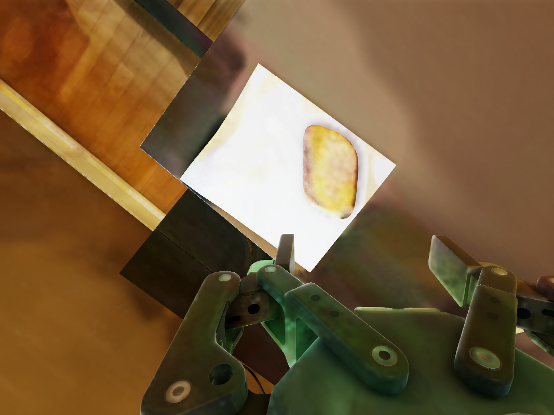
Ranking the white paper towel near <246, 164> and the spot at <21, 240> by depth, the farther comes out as the spot at <21, 240>.
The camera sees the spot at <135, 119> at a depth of 107 cm.
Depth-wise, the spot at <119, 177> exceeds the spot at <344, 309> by 106 cm.
